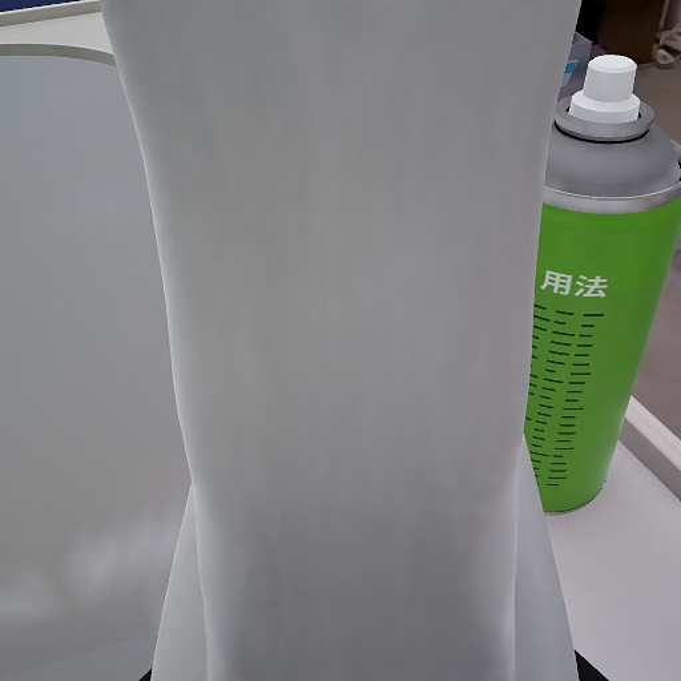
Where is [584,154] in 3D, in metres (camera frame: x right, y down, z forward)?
(0.077, -0.058, 0.222)

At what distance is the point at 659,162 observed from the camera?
0.729 ft

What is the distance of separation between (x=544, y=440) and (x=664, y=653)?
0.089 metres

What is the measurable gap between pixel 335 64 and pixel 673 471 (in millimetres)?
331

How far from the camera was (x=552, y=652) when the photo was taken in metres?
0.075

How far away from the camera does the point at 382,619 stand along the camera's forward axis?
0.044 metres

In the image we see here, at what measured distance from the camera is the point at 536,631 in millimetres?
75

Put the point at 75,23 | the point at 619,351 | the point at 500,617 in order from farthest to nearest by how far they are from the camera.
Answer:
the point at 75,23
the point at 619,351
the point at 500,617

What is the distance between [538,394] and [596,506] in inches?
3.22

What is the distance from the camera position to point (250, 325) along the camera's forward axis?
0.037m

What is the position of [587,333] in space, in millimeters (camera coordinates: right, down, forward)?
(87, -3, 248)

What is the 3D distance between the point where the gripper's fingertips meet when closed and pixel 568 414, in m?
0.188

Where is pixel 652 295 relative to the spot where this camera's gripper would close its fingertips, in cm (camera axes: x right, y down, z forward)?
(10.6, -6.5, 14.0)

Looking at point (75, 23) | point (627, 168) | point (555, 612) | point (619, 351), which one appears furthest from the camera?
point (75, 23)

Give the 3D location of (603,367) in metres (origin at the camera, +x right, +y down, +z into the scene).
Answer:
(0.097, 0.010, 0.259)

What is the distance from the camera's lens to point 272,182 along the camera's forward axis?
33mm

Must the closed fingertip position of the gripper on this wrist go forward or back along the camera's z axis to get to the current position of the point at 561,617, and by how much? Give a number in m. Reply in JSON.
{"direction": "back", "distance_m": 0.027}

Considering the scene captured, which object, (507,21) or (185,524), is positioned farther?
(185,524)

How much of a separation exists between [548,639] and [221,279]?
2.36 inches

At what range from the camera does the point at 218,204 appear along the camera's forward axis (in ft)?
0.113

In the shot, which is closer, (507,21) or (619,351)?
(507,21)

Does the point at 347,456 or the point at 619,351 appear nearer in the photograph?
the point at 347,456

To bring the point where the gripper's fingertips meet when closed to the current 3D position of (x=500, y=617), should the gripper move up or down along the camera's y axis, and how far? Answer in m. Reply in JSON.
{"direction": "up", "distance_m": 0.029}

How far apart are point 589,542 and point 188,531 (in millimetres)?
257

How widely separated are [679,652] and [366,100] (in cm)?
29.6

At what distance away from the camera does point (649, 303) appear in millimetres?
249

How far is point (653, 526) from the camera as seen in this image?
1.015ft
